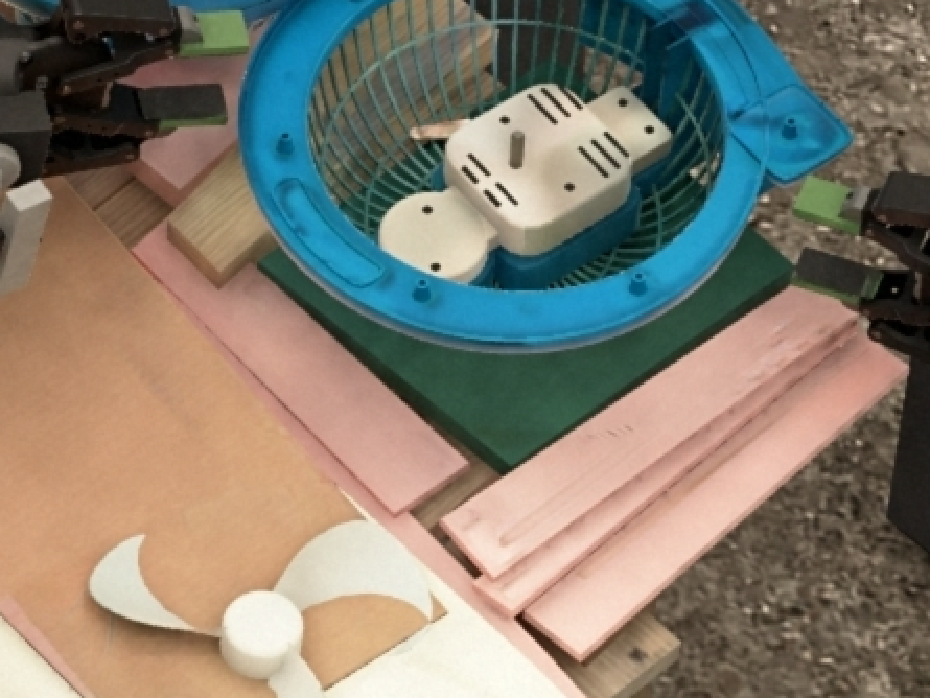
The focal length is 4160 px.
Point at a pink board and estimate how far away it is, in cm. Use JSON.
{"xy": [318, 368], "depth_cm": 229.6}
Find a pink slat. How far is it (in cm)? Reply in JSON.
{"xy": [575, 538], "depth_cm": 226.0}
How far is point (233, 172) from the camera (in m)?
2.344
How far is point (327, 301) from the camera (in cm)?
231.1
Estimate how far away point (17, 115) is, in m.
2.145
